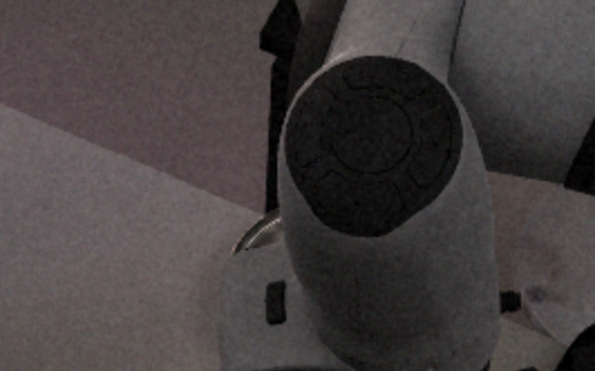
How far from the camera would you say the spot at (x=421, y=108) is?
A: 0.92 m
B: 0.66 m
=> B: 0.66 m
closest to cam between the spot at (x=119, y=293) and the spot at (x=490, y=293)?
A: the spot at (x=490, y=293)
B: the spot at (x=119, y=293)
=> A: the spot at (x=490, y=293)
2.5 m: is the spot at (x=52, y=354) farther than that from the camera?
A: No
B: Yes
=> A: No
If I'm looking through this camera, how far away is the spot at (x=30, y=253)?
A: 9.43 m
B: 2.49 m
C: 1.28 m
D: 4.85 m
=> C: 1.28 m
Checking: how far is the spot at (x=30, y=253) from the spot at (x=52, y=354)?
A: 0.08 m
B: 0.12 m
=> A: 0.08 m
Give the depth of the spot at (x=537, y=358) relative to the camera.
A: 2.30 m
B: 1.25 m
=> B: 1.25 m
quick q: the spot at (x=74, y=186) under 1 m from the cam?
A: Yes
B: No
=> B: No
